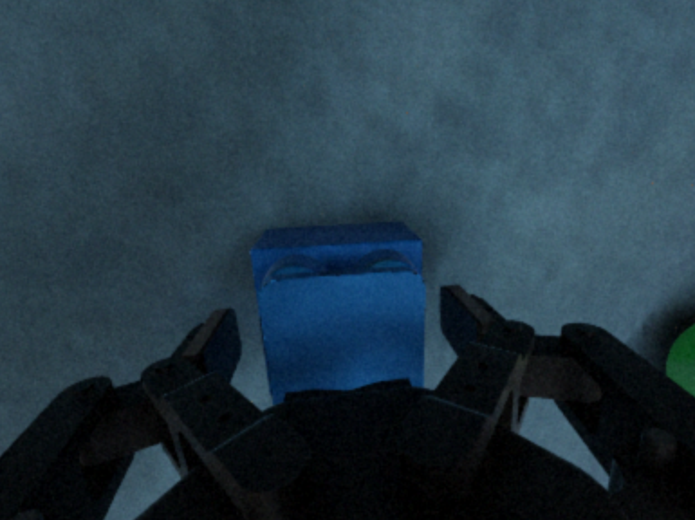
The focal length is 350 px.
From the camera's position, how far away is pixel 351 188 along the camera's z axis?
15.9 centimetres

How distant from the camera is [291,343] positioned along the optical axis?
11.5cm

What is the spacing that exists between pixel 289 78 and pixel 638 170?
6.52 inches

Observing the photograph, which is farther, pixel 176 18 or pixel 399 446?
pixel 176 18

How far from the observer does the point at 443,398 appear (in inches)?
2.72

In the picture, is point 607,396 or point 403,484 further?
point 607,396

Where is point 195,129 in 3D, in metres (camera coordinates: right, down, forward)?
(-0.063, -0.054, 0.149)

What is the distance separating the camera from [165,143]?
0.15m

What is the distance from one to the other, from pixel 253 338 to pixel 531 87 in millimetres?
173

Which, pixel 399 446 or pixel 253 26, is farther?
pixel 253 26

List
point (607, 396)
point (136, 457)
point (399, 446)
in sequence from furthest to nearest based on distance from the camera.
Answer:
point (136, 457), point (607, 396), point (399, 446)

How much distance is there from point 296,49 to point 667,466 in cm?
16.5

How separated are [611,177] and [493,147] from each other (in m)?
0.06

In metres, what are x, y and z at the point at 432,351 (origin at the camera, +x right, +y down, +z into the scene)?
(0.046, 0.050, 0.186)

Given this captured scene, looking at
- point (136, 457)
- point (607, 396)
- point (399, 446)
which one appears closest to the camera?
point (399, 446)

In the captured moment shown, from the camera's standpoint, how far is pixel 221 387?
0.261 feet

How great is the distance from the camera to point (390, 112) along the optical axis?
0.15 meters

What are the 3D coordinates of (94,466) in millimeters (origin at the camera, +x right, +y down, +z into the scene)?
(-66, 54, 92)

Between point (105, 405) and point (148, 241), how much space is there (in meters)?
0.09

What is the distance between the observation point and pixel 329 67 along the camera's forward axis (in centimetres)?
14.5

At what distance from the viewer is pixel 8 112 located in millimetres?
144

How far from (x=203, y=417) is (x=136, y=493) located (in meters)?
0.19

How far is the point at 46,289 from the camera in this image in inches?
6.50
